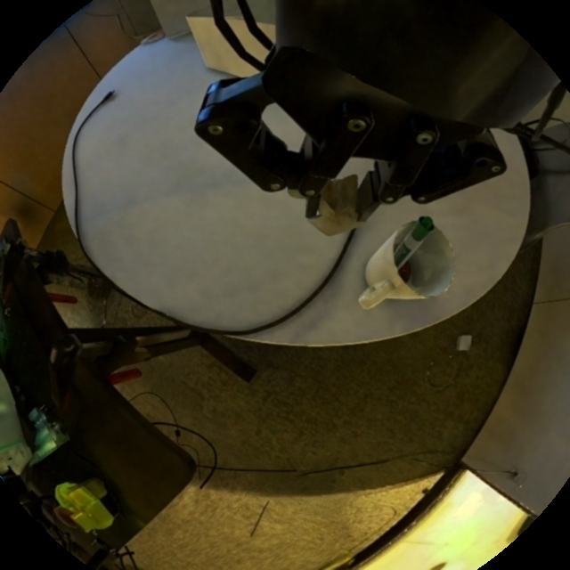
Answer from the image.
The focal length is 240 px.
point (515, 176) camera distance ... 350mm
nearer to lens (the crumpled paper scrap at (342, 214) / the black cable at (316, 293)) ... the crumpled paper scrap
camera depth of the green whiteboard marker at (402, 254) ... 244mm
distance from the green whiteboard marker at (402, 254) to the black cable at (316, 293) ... 117mm
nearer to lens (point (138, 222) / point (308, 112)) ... point (308, 112)
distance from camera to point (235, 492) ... 890mm
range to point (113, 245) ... 320mm
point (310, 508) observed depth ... 874mm
